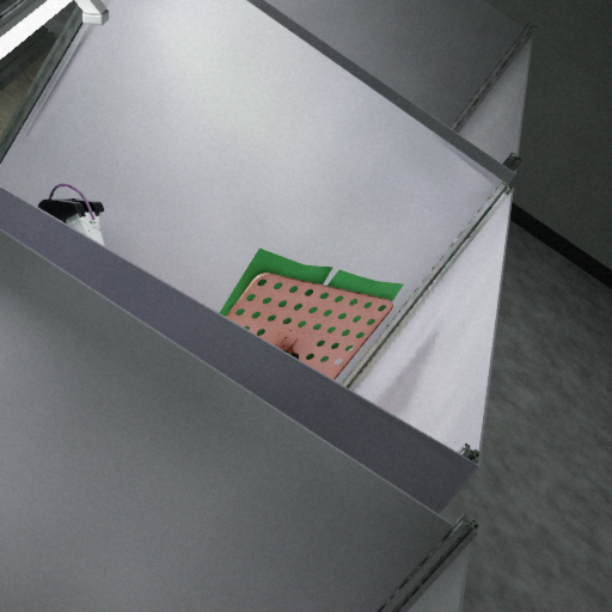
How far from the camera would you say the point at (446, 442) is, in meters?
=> Approx. 2.64 m
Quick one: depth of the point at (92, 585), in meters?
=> Approx. 2.42 m
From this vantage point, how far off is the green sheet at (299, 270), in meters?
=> Approx. 3.07 m
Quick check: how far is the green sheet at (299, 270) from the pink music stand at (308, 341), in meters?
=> Approx. 0.23 m
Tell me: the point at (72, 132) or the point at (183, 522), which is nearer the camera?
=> The point at (183, 522)
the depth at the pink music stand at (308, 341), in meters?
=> Approx. 3.25 m
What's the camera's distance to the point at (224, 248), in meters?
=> Approx. 3.67 m
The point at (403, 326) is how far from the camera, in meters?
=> Approx. 3.67 m
